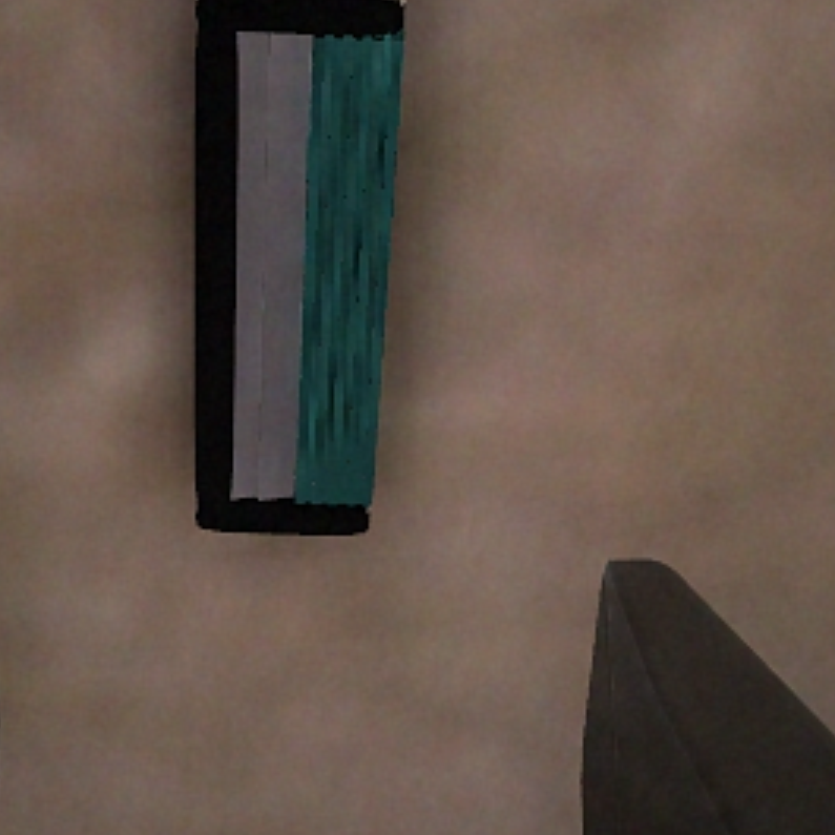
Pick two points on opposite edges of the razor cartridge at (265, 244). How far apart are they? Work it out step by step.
Actual size ≈ 1.1 cm
Edges: (195, 244), (389, 244)
Size in pixels = 389 - 195 = 194 px
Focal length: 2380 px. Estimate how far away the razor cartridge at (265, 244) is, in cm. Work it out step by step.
Distance from the camera = focal length · actual size / size in pixels = 2380 · 1.1 / 194 = 13.5 cm
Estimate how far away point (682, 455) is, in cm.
15.0
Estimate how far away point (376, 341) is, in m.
0.138
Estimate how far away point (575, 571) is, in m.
0.157
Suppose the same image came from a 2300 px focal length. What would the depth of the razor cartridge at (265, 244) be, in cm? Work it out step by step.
Distance from the camera = focal length · actual size / size in pixels = 2300 · 1.1 / 194 = 13.0 cm
